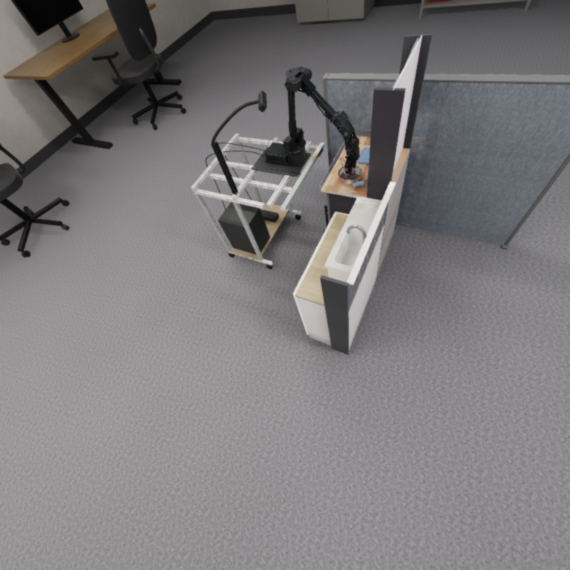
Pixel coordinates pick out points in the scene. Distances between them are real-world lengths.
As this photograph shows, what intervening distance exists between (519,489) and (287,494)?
0.896 metres

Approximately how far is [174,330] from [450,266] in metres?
1.654

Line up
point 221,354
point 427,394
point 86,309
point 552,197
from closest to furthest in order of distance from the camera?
1. point 427,394
2. point 221,354
3. point 552,197
4. point 86,309

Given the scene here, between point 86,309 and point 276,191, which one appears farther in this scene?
point 86,309

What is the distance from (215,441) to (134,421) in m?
0.476

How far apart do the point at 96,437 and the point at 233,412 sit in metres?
0.750

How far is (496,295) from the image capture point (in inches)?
57.55

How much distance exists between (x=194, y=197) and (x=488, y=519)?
100.85 inches

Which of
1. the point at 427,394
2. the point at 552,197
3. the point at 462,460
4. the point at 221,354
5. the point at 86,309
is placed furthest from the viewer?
the point at 86,309

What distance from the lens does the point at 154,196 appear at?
2.477 metres

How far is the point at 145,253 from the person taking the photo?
2127 mm

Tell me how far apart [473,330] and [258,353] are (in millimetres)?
1094

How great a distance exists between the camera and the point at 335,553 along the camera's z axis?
3.546ft

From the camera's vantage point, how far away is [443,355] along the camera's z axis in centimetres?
136.4

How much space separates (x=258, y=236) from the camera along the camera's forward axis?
1.712 meters

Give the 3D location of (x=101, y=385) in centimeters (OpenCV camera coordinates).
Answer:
(-106.1, 58.1, 163.5)

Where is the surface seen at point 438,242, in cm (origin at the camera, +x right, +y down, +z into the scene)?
(91.5, -25.5, 169.1)

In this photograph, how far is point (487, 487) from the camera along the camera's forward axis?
42.99 inches

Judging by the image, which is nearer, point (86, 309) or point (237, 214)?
point (237, 214)

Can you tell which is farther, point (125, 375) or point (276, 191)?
point (125, 375)

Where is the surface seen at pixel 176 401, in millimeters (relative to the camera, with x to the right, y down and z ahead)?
(-577, 617, 1503)

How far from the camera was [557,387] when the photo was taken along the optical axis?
3.981 feet

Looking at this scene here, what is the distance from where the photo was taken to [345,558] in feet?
3.504
